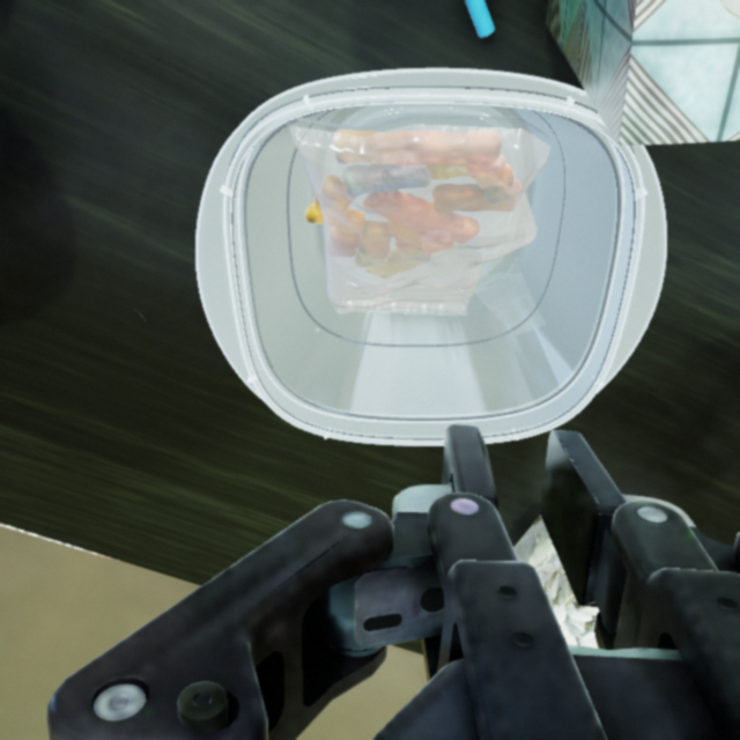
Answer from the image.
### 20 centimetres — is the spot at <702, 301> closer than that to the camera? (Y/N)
N

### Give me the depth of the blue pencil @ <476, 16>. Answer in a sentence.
The distance from the camera to the blue pencil @ <476, 16> comes out to 29.2 centimetres.

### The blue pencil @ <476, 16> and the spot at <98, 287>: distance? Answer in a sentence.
distance from the blue pencil @ <476, 16> to the spot at <98, 287> is roughly 22.6 centimetres

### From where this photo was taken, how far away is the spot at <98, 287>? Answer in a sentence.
Seen from the camera, the spot at <98, 287> lies at a depth of 37.9 centimetres.

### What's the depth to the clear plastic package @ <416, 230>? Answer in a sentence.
From the lens, the clear plastic package @ <416, 230> is about 27.8 centimetres away.

